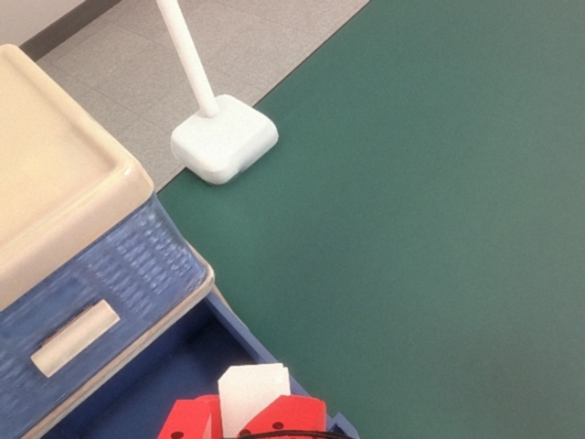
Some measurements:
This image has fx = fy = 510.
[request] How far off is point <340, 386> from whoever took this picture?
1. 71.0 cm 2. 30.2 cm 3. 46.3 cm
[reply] 2
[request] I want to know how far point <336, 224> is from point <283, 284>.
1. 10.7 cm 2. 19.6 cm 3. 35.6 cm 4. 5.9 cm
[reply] 4
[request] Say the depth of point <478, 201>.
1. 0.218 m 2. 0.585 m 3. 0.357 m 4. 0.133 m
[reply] 3
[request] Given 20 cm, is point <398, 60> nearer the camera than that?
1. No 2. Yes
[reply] 1
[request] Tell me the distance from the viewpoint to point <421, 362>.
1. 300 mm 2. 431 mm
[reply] 1
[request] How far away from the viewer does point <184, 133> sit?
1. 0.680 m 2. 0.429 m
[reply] 2
